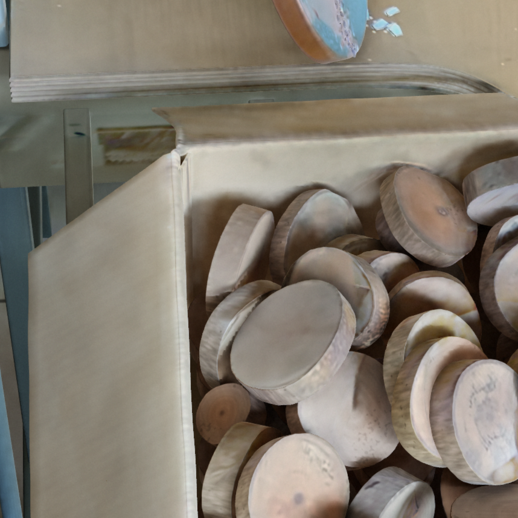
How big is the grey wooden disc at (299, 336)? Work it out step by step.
Actual size ≈ 7.8 cm
Edges: (247, 389), (341, 294)
Size in the image = √((341 - 247)² + (389 - 294)²) = 134 px
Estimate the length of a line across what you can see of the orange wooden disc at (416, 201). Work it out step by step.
Actual size ≈ 6.9 cm
Edges: (393, 172), (461, 257)
Size in the image = √((461 - 393)² + (257 - 172)²) = 109 px
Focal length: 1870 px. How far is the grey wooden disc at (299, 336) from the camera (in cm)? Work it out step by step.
Depth = focal length · actual size / size in the image = 1870 · 7.8 / 134 = 108.9 cm
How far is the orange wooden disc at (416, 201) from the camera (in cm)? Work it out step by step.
Depth = focal length · actual size / size in the image = 1870 · 6.9 / 109 = 118.4 cm
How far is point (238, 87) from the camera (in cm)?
133.0
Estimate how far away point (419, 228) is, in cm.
115.1
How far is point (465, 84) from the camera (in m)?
1.327
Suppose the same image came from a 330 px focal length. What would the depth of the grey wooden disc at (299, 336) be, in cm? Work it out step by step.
Depth = focal length · actual size / size in the image = 330 · 7.8 / 134 = 19.2 cm
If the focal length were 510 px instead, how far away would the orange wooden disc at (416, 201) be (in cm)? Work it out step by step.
Depth = focal length · actual size / size in the image = 510 · 6.9 / 109 = 32.3 cm
